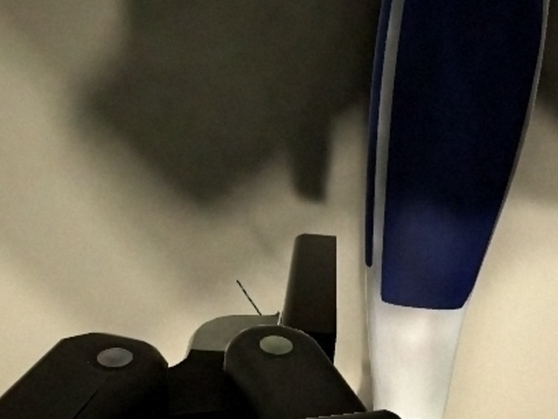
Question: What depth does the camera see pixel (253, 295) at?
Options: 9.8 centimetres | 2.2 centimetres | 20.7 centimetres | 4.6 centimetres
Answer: 20.7 centimetres

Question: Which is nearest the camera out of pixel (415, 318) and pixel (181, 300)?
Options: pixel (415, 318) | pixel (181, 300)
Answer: pixel (415, 318)

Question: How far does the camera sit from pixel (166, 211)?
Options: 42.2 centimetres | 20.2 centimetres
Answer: 20.2 centimetres

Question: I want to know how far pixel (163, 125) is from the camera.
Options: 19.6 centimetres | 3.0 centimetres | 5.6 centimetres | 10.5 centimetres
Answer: 19.6 centimetres

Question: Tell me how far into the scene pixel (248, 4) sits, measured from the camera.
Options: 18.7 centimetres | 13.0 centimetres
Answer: 18.7 centimetres

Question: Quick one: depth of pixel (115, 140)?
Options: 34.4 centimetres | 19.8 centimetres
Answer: 19.8 centimetres

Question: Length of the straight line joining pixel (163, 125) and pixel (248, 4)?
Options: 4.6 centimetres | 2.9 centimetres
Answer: 2.9 centimetres

